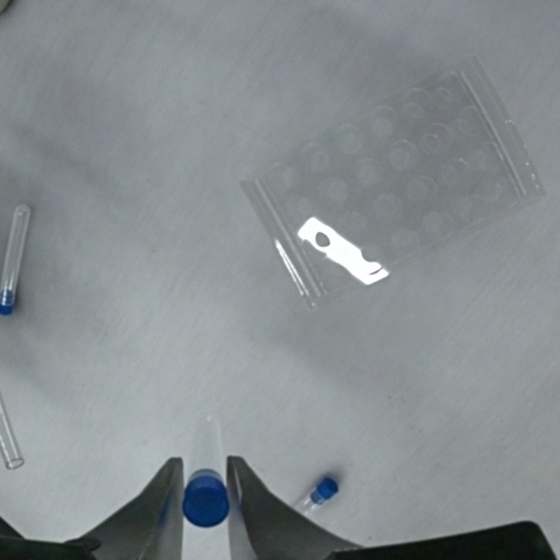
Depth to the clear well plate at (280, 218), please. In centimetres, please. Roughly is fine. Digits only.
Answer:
22
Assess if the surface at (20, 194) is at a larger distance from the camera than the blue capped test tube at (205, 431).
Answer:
yes
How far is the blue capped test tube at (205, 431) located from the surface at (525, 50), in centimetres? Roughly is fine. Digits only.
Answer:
25
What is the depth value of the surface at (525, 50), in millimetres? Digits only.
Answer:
206
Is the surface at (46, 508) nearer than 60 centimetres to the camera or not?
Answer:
yes
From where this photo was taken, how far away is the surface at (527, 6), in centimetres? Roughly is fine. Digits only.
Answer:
20
